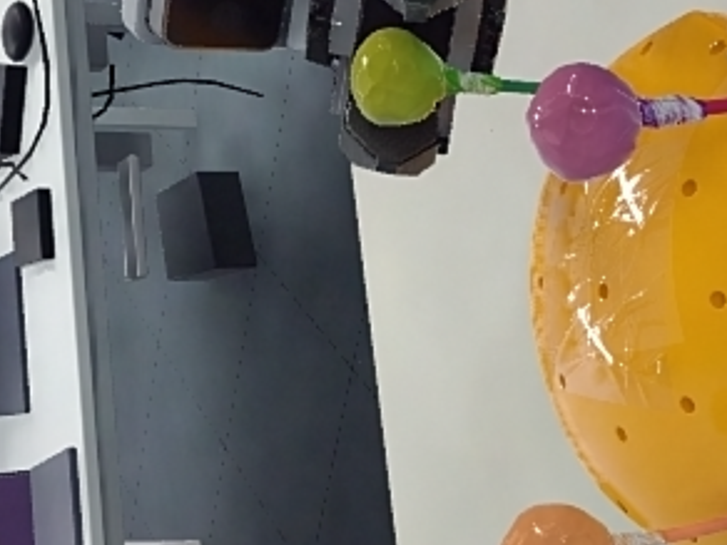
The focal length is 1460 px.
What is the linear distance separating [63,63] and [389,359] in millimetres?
1013

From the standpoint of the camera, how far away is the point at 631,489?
1.307 feet

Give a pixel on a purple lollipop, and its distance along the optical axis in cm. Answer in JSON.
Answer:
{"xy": [598, 123], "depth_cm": 31.3}

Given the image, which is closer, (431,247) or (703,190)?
(703,190)

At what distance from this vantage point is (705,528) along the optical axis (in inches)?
14.03

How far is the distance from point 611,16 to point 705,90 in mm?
388

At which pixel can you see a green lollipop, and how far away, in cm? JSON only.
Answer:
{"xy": [392, 60], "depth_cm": 39.2}

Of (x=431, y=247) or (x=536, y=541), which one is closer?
(x=536, y=541)

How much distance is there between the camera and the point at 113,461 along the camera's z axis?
5.993 feet

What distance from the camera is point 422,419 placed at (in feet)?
3.071

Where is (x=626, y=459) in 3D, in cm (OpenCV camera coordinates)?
(7.1, 5.1, 39.2)

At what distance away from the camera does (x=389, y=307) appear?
3.187 feet

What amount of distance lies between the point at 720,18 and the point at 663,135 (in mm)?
43

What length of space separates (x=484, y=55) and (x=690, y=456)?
0.159m

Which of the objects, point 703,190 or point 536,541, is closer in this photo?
point 536,541

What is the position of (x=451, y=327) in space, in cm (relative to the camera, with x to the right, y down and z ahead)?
(5.5, 3.4, 89.9)

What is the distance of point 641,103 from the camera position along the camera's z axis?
32.9cm

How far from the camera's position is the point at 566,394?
1.353ft

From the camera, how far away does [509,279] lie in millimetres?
838
